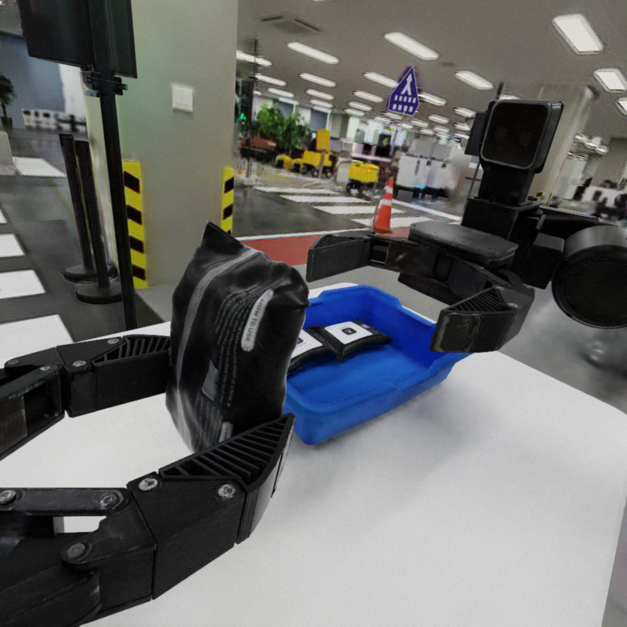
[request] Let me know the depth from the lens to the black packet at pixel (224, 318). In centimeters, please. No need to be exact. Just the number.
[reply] 14
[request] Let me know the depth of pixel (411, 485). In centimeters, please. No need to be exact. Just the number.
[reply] 37
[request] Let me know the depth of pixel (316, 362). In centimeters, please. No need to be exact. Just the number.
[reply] 54
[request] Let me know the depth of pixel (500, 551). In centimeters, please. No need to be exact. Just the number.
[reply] 32
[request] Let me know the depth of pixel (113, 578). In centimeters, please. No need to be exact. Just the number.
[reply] 9
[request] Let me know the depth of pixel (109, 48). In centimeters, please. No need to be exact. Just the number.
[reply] 118
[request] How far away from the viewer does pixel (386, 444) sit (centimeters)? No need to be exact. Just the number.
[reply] 41
